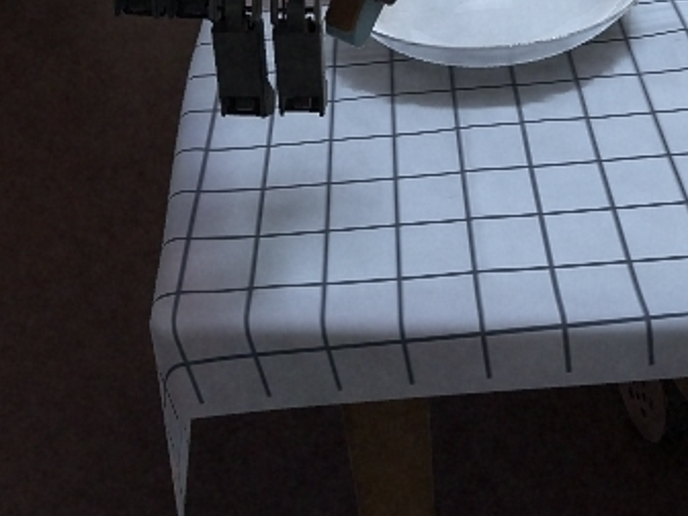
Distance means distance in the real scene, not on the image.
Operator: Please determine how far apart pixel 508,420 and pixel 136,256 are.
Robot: 69.5 cm
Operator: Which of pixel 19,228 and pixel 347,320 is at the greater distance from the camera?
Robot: Pixel 19,228
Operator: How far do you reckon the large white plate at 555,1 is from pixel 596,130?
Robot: 15.4 cm
